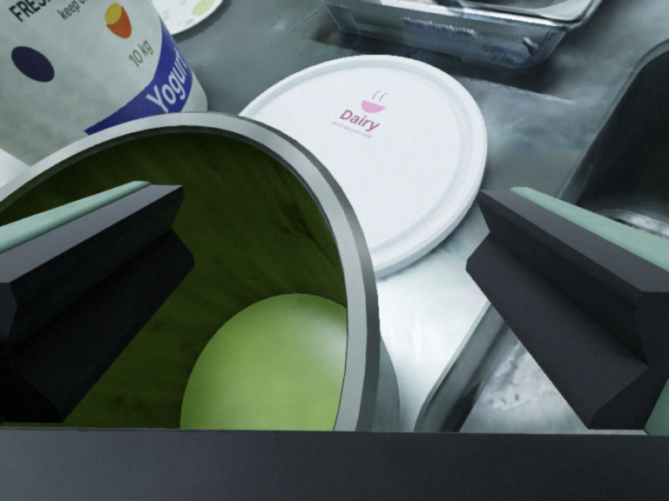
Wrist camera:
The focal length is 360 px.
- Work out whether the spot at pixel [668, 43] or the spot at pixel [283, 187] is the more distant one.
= spot at pixel [668, 43]
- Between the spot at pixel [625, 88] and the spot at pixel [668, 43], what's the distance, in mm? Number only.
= 70
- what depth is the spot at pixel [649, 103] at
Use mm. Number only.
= 390
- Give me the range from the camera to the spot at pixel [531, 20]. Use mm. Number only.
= 289
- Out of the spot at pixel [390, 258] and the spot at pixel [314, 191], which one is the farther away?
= spot at pixel [390, 258]
